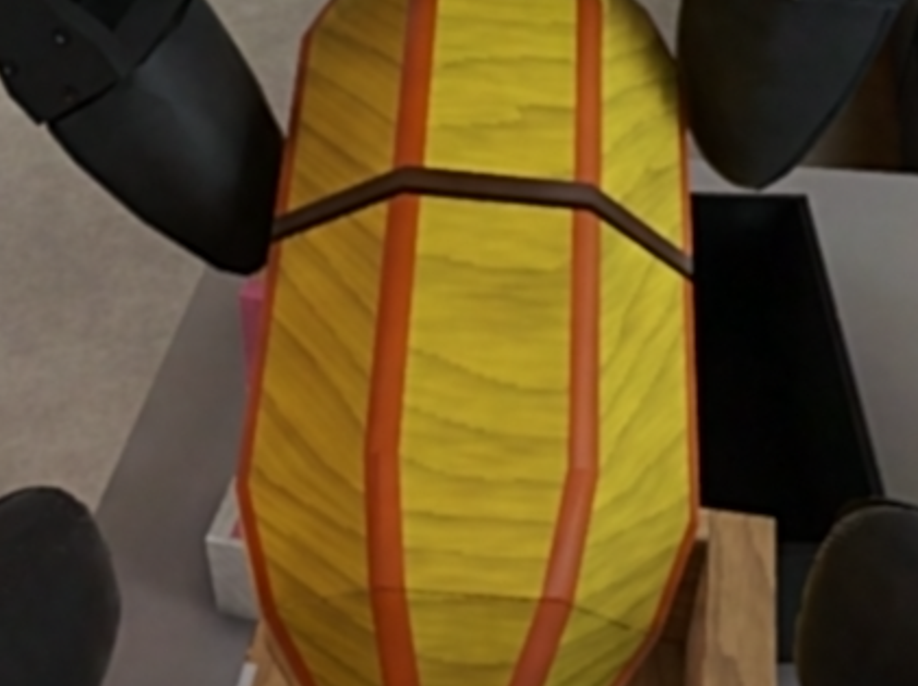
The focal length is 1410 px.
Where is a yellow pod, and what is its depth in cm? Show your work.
Position in the image: (544, 380)
Edges: (244, 546), (675, 586)
Span in pixels = √((675 − 244)² + (586 − 546)²) = 433 px
Physical span ≈ 4.2 cm
Depth = focal length × physical span ÷ span in pixels = 1410 × 4.2 ÷ 433 = 13.7 cm
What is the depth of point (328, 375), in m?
0.136
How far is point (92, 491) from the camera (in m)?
1.301
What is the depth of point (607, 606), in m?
0.130
